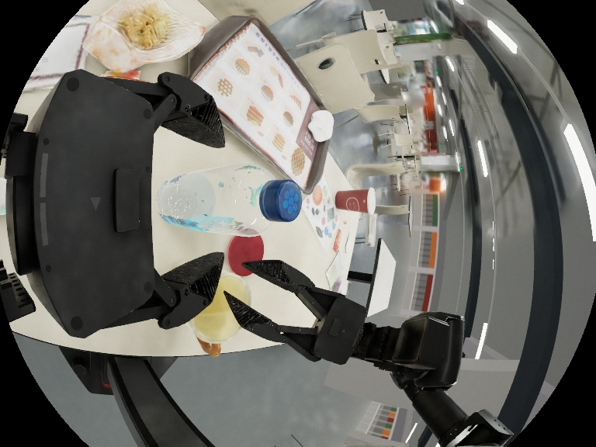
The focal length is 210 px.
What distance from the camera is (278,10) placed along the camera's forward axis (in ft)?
1.253

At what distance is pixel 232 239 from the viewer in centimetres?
35.8

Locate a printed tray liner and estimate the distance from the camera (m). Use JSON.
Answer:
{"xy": [254, 67], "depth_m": 0.347}

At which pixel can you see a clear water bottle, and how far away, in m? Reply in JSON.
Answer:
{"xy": [235, 193], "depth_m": 0.143}

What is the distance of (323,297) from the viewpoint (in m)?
0.262

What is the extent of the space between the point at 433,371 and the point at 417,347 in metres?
0.168

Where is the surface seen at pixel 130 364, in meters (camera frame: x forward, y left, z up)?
(0.392, 0.508, -0.428)

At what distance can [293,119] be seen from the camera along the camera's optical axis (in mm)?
469

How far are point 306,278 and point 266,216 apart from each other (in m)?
0.142

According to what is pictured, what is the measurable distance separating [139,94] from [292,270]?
24.2 cm

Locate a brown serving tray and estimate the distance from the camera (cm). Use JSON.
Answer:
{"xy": [222, 30], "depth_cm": 25.0}

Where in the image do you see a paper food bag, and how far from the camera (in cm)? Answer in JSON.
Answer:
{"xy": [188, 29], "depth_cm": 17.4}

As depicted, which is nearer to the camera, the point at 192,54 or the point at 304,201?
the point at 192,54

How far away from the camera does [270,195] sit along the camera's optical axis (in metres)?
0.138

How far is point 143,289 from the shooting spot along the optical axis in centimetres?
6.3

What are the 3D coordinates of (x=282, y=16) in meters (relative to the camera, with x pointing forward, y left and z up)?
(0.402, 0.046, 0.602)

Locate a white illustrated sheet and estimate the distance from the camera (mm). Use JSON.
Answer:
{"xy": [322, 220], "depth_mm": 631}

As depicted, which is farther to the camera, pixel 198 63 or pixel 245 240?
pixel 245 240

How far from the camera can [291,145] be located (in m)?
0.472

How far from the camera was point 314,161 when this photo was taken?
0.557 m

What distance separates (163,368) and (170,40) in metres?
1.025

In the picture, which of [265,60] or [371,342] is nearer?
[371,342]

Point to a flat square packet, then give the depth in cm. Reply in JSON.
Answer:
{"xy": [337, 265], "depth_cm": 74.3}
